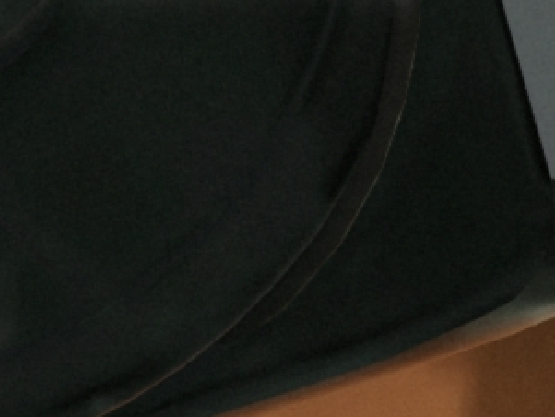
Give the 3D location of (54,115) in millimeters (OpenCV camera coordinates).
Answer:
(-24, -10, 160)

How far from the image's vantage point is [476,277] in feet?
0.56

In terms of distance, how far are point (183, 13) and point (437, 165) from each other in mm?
33

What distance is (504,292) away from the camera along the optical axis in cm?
17.0

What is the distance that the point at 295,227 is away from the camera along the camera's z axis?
16.0 centimetres

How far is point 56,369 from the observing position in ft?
0.51

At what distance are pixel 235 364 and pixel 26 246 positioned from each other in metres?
0.03

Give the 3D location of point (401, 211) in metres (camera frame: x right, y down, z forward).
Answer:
(0.014, 0.000, 0.168)

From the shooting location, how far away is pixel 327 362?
0.545ft

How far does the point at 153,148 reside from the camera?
0.16 meters

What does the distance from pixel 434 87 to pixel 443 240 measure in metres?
0.02

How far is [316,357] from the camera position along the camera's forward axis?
0.544ft

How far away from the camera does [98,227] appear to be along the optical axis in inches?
6.30

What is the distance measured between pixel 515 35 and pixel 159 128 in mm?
43

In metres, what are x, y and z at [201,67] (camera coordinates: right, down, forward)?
(-0.008, -0.015, 0.163)

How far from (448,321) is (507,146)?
0.02 meters

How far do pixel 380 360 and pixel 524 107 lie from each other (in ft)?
0.11

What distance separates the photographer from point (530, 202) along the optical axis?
171 mm
